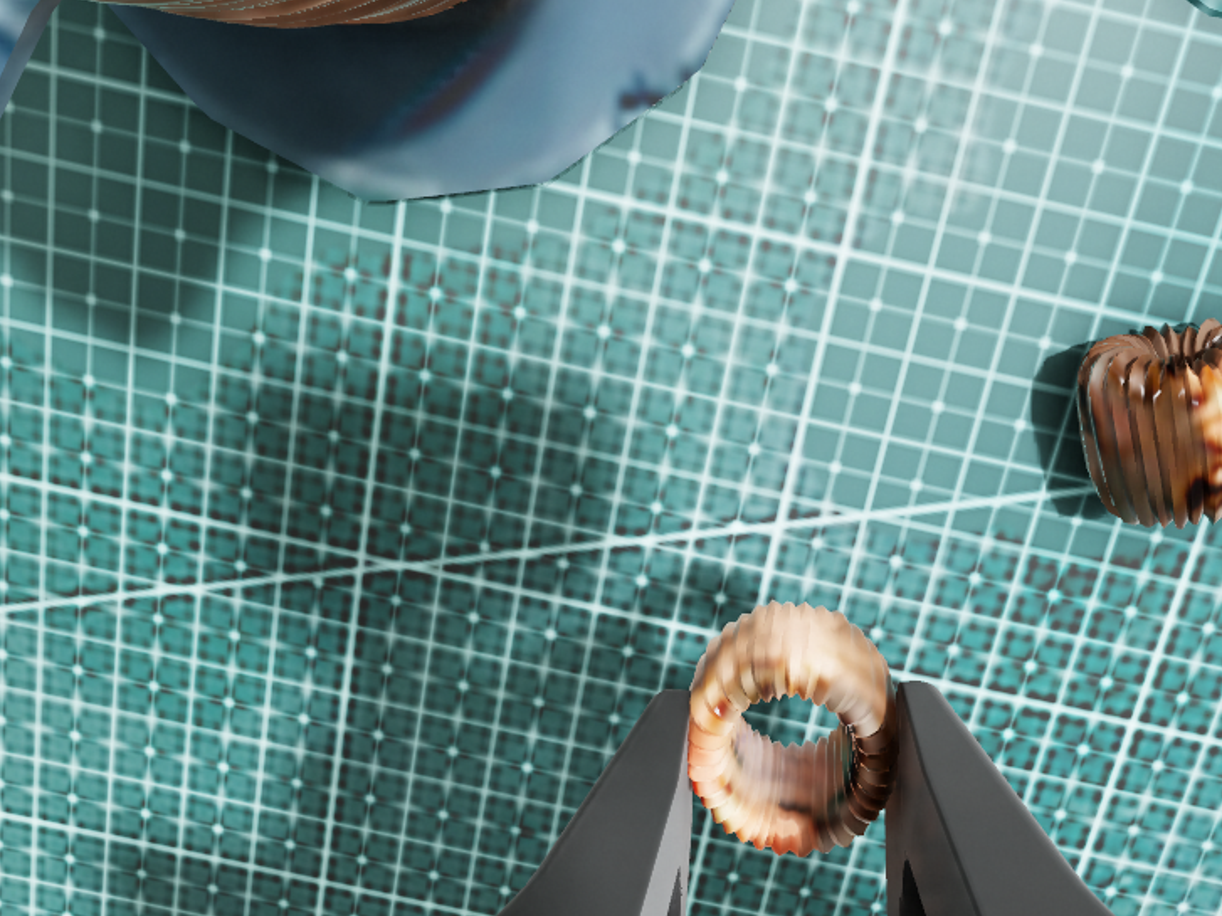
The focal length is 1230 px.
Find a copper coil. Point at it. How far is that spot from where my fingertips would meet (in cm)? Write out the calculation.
Where the fingertips would meet: pixel (790, 736), depth ≈ 11.2 cm
Copper coil: pixel (816, 654), depth ≈ 10.1 cm
Forward = object depth - fingertip depth = 10.1 - 11.2 = -1.1 cm
Right of the fingertips ≈ 0.1 cm
Down from the fingertips ≈ -0.9 cm
Straight-line distance = sqrt(forward^2 + right^2 + down^2) = sqrt((-1.1)^2 + 0.1^2 + (-0.9)^2) = 1.4 cm
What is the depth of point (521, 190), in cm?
13.9
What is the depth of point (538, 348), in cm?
14.5
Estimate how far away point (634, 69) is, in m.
0.13
